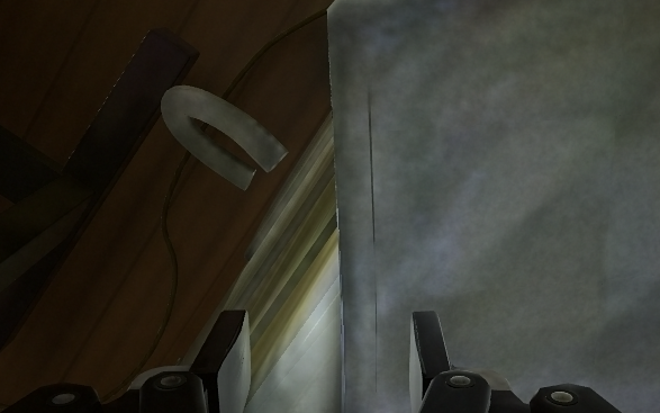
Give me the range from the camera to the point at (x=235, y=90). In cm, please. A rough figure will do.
about 114 centimetres
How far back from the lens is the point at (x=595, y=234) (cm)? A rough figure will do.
about 21 centimetres
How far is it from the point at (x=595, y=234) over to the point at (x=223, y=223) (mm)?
about 1025 millimetres
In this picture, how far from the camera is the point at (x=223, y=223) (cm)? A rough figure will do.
about 121 centimetres
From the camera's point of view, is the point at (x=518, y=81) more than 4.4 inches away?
yes
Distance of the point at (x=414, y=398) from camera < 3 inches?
no
